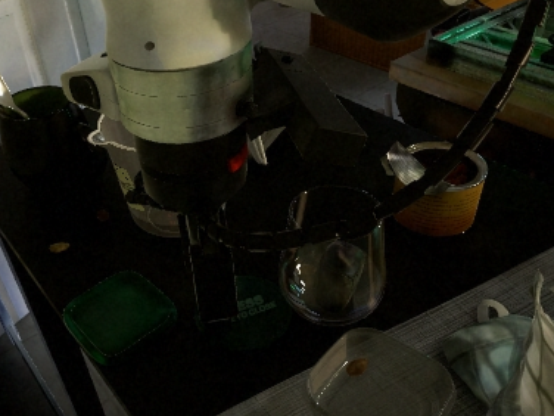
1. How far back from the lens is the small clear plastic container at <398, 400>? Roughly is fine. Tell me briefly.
Looks like 0.42 m.
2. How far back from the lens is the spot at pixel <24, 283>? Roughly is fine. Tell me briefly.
Looks like 0.81 m.
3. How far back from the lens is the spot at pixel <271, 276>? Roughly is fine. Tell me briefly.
Looks like 0.53 m.
